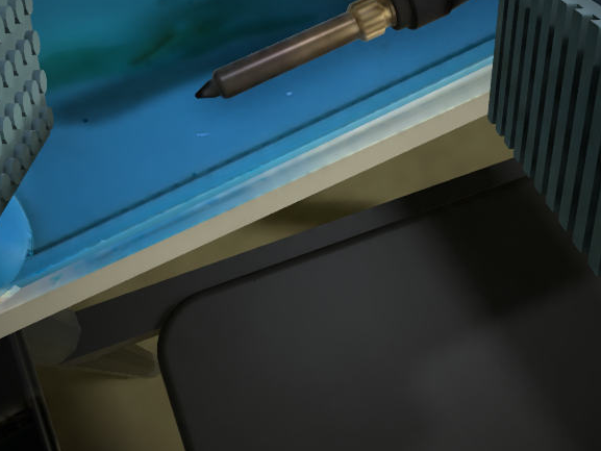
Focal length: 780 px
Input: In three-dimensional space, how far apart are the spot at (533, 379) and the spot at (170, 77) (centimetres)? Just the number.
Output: 36.2
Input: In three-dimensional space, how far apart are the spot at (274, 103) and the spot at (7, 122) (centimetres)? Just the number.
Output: 15.2
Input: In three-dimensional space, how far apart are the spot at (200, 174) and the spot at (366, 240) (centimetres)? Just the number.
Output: 31.4
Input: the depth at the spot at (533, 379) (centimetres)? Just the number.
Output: 51.0
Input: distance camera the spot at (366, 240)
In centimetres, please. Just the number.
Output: 53.3
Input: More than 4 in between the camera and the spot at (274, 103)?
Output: yes
